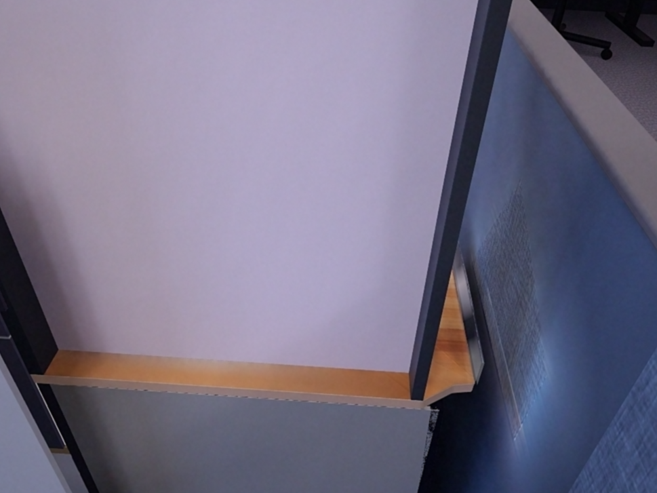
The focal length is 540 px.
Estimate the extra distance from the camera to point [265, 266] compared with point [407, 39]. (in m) 0.112
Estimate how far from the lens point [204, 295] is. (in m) 0.448
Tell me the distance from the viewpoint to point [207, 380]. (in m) 0.480
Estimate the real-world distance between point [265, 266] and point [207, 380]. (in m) 0.131
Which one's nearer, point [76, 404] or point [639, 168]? point [639, 168]
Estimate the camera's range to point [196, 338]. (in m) 0.481
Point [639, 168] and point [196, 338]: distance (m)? 0.366
